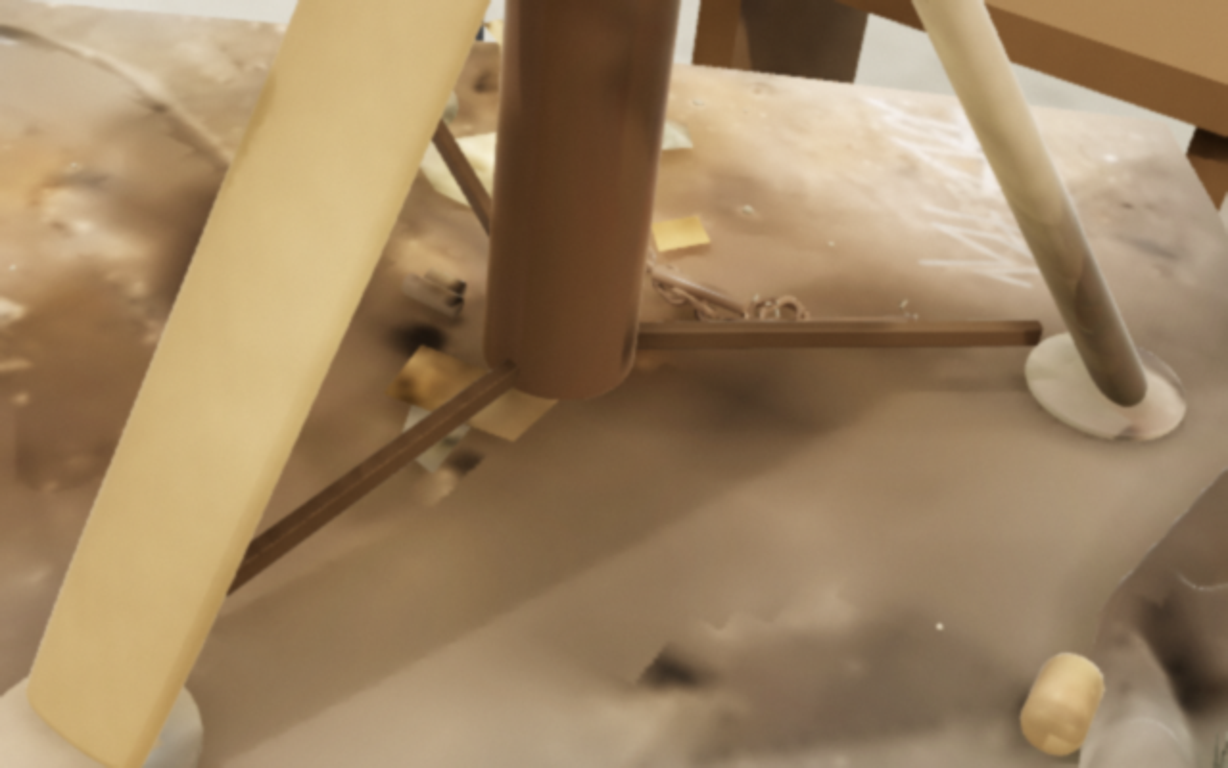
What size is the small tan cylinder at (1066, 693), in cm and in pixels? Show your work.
Real size ~ 2.1 cm
Edges: (1041, 750), (1084, 657)
Size in the image = sqrt((1084 - 1041)**2 + (750 - 657)**2) = 102 px
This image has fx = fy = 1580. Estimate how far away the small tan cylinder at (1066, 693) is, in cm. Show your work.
Depth = focal length * real size / size in the image = 1580 * 2.1 / 102 = 32.5 cm
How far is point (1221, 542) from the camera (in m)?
0.363
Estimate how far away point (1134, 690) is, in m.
0.326
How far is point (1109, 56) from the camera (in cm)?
91.3
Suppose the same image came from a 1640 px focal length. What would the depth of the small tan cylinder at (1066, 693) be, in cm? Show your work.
Depth = focal length * real size / size in the image = 1640 * 2.1 / 102 = 33.8 cm
